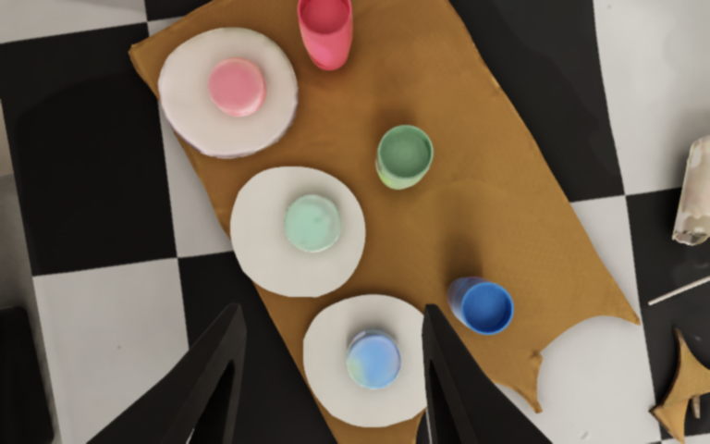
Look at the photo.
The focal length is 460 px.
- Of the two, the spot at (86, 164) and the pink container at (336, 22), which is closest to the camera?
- The closer one is the pink container at (336, 22).
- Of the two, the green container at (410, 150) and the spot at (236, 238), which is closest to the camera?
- The closer one is the green container at (410, 150).
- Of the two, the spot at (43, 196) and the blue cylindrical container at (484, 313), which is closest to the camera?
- The closer one is the blue cylindrical container at (484, 313).
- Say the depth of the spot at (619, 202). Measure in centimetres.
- Approximately 26.1 centimetres.
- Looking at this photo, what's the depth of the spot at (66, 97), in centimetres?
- That's 26.9 centimetres.
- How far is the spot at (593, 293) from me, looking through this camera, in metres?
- The camera is 0.252 metres from the spot at (593, 293).
